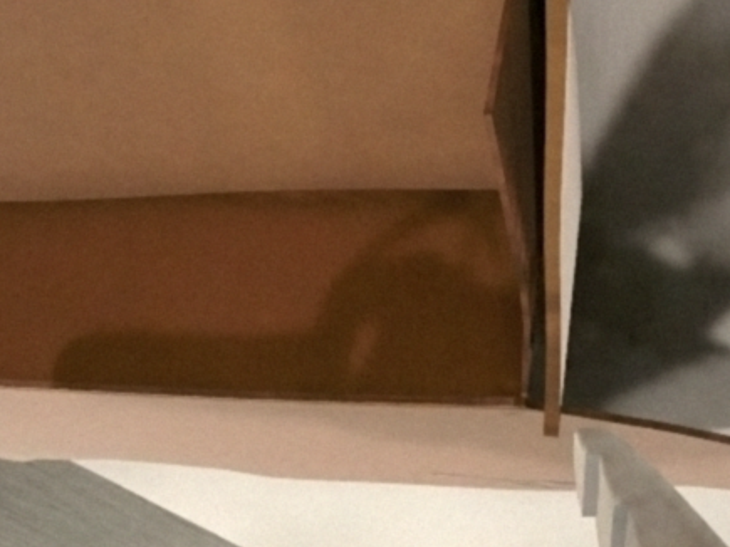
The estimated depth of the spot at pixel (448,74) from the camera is 0.173 m.
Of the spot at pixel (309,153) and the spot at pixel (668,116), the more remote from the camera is the spot at pixel (309,153).
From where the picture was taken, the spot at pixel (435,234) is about 0.188 m away.
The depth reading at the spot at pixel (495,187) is 0.192 m.
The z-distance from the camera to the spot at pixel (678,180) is 0.179 m.
